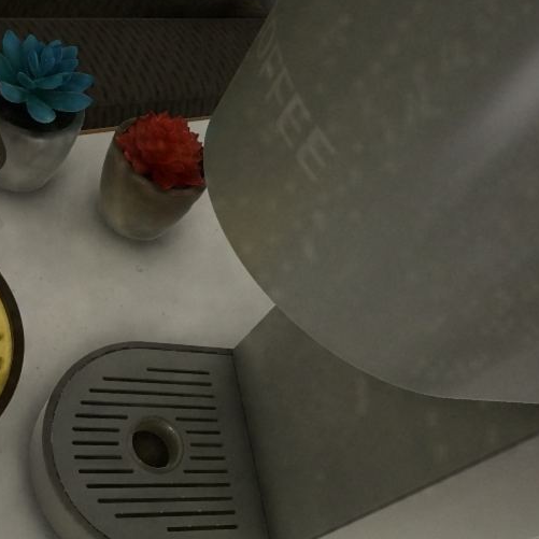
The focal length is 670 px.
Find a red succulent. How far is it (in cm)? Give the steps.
Pixel: (154, 167)
Endpoints: (152, 112), (152, 238)
Size in pixels = 238 - 112 = 126 px
Real size: about 7.4 cm
Distance from the camera = focal length * real size / size in pixels = 670 * 7.4 / 126 = 39.3 cm
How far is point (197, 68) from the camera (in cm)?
62.2
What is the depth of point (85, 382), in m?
0.308
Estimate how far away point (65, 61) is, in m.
0.355
